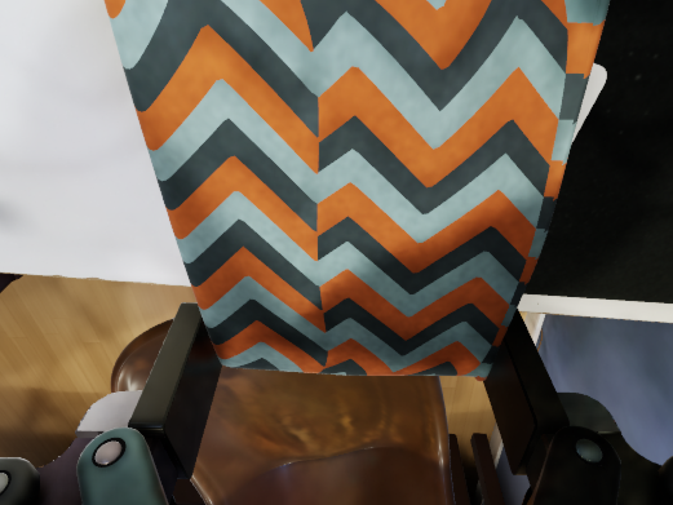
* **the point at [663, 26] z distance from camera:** 145 mm.
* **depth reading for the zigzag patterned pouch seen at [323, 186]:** 84 mm.
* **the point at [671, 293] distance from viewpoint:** 218 mm.
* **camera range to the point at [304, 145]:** 79 mm.
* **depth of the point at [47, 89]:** 170 mm.
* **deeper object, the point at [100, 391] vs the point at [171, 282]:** The point at [100, 391].
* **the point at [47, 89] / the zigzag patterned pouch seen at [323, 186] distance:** 150 mm.
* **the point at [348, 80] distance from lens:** 71 mm.
